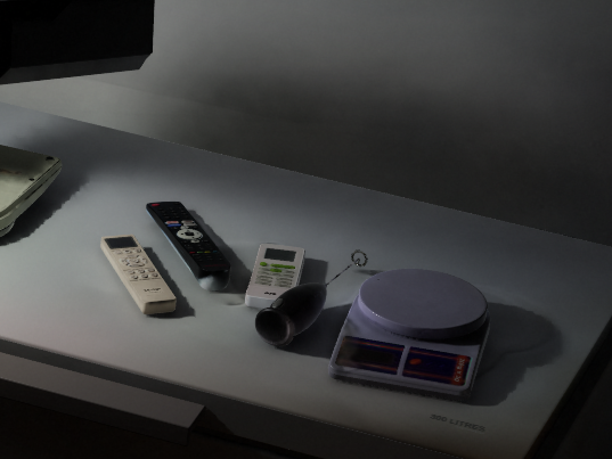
measured depth of the black tv remote at (168, 218) - 3.44 m
depth to pixel (21, 308) - 3.24 m
the cream remote at (130, 257) range from camera - 3.33 m
far object the lilac kitchen scale at (407, 341) vs pixel (246, 21) - pixel (246, 21)
pixel (311, 70) z-depth - 3.75 m
pixel (546, 189) distance to camera - 3.70 m
